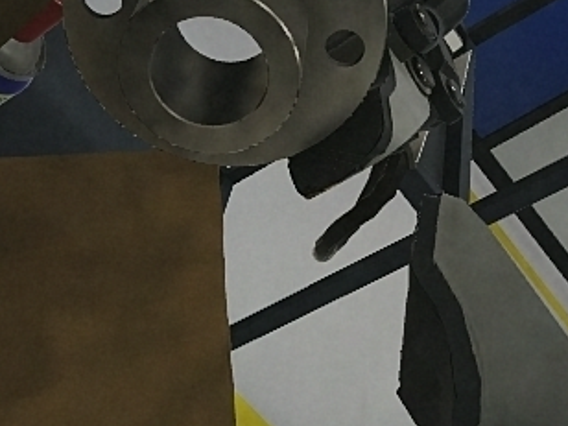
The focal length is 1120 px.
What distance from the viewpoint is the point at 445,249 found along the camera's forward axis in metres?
0.117

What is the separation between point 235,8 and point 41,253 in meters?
0.229

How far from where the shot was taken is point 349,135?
0.647 ft

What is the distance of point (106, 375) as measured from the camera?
0.346 metres

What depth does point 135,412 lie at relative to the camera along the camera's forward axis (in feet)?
1.104

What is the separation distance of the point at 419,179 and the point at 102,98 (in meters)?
0.715

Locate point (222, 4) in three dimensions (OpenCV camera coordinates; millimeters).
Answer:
(-9, -31, 166)

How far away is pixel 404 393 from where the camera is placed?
12.7cm

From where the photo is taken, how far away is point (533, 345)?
0.356ft

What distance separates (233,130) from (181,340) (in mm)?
186

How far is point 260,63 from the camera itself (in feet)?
0.628

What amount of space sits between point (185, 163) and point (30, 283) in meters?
0.072

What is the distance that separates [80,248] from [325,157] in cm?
19.8

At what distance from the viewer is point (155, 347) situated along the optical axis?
35.1 cm

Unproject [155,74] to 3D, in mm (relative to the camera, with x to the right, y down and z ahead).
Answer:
(-20, -22, 176)

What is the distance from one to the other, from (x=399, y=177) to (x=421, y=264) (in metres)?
0.217

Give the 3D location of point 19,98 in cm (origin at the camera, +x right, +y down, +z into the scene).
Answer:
(-26.4, -11.4, 112.6)

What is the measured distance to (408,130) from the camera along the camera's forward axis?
203 mm
